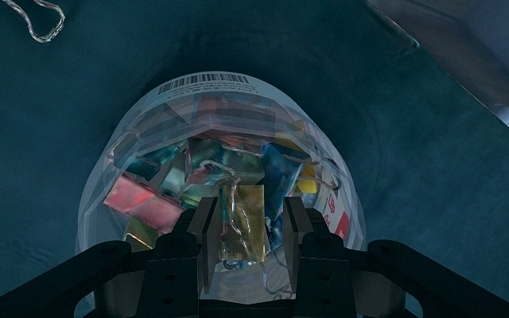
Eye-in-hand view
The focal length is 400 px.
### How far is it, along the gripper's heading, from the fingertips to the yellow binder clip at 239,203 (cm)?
Estimated 1.3 cm.

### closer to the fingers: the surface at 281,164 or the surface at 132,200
The surface at 281,164 is nearest.

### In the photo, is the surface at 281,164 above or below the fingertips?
In the photo, the surface at 281,164 is above the fingertips.

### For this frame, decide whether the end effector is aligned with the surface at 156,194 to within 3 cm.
No

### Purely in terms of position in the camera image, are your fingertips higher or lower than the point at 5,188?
In the camera image, the fingertips appear lower than the point at 5,188.

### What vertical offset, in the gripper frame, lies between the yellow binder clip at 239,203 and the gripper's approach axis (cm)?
Jog 0.4 cm up.

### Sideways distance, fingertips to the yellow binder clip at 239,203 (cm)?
0.5 cm left, approximately.

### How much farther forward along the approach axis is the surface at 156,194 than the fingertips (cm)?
About 1.4 cm along the axis.

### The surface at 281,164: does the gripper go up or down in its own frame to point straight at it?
Go up.

